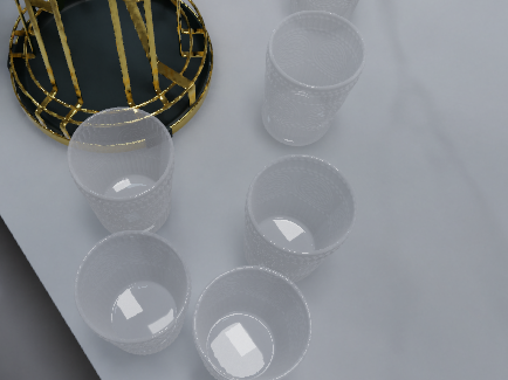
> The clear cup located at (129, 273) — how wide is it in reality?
8.0cm
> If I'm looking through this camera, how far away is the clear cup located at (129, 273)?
42.2cm
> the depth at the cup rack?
48.4cm
